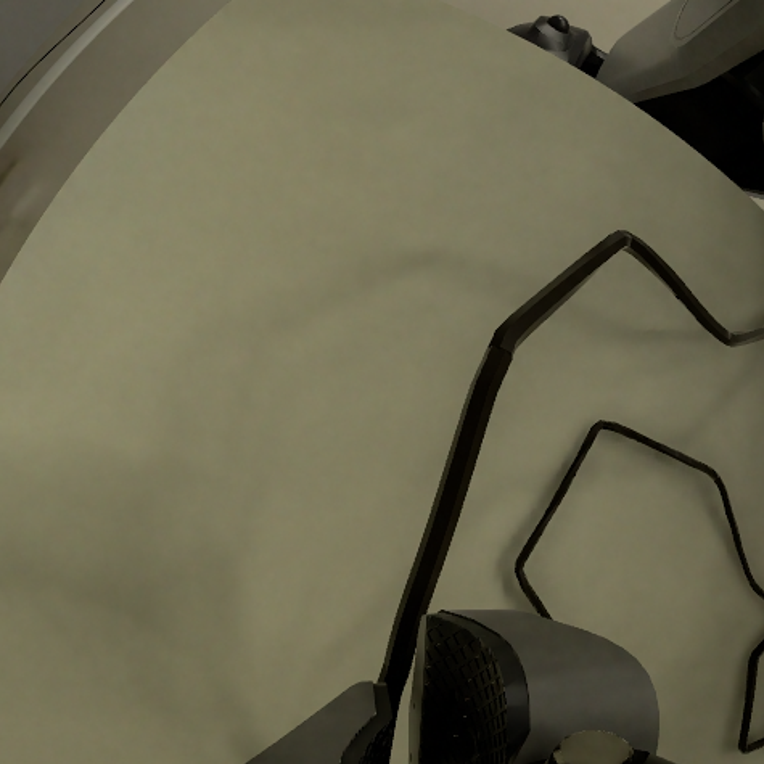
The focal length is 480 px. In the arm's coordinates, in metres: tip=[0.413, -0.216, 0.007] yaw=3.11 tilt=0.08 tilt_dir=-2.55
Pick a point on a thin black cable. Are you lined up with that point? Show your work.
Thin black cable: pixel (560, 496)
Spot straight below the gripper: (368, 611)
Gap right in the image ≈ 0.060 m
Gap up in the image ≈ 0.034 m
Image right, in the arm's axes = (cos(yaw), sin(yaw)) = (cos(3.11), sin(3.11)) = (-1.000, 0.032)
Image up, in the arm's axes = (-sin(yaw), cos(yaw)) = (-0.032, -1.000)
Move = gap right × image right + gap up × image up = 0.060 × (-1.000, 0.032) + 0.034 × (-0.032, -1.000) = (-0.061, -0.032) m
Target = tip + move = (0.413, -0.216) + (-0.061, -0.032) = (0.352, -0.248) m
Distance to move = √((-0.061)² + (-0.032)²) = 0.069 m
Lined up (within 0.02 m)? 0.069 ≥ 0.02, so no
